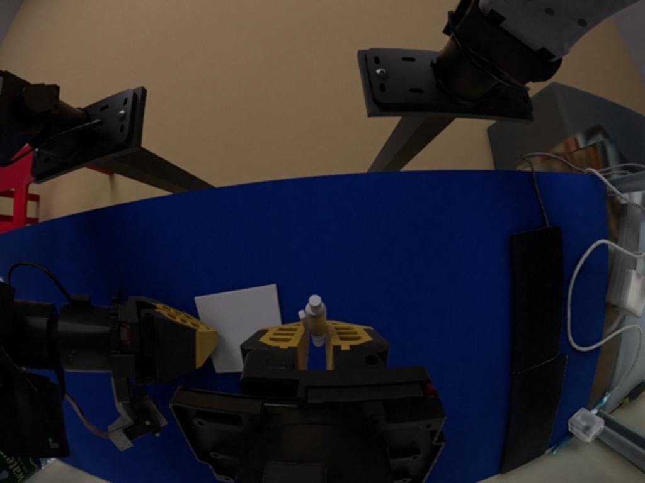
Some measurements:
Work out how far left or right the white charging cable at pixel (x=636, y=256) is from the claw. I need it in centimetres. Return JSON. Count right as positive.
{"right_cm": 40.3}
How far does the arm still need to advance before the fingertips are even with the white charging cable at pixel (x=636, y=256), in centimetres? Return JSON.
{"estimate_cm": 3.3}
